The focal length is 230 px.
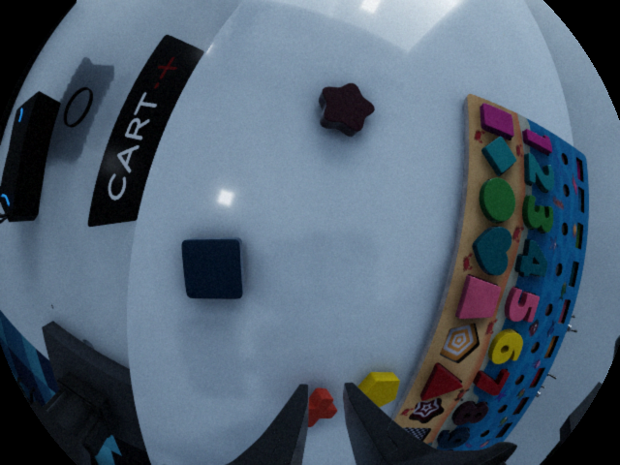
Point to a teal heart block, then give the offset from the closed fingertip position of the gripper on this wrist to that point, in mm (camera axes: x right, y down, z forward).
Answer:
[497, 262], offset (129, -55, 34)

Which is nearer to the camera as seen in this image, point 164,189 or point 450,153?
point 164,189

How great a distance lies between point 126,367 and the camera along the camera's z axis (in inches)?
5.83

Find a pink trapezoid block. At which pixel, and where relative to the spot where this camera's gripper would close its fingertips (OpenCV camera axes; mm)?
[477, 297], offset (113, -29, 38)

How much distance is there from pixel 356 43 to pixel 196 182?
0.486 feet

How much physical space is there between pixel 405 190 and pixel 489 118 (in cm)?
10.3

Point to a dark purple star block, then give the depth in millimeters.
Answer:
[352,108], 114 millimeters

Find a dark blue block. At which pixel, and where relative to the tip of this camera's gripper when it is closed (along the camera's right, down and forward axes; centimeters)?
(201, 264), offset (-6.3, -6.0, 1.6)

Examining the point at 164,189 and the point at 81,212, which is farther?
the point at 81,212

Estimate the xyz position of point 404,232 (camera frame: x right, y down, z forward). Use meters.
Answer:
(0.062, 0.000, 0.139)

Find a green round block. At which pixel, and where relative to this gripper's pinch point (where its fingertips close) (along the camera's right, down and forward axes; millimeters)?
(494, 202), offset (126, -98, 35)

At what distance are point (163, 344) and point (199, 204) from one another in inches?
3.81

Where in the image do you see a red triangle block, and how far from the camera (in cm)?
[437, 380], 13.2 cm

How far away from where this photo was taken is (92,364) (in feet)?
0.40

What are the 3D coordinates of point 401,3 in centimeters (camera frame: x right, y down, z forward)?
(9.0, -22.4, 12.7)

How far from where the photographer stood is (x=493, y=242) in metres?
0.13

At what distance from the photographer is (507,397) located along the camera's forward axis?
0.394ft

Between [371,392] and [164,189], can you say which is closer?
[164,189]

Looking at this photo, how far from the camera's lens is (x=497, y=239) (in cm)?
12.5

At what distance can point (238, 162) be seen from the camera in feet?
0.39

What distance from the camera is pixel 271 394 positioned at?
13.2cm

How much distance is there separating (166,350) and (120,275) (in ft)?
0.28

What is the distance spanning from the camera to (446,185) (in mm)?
144
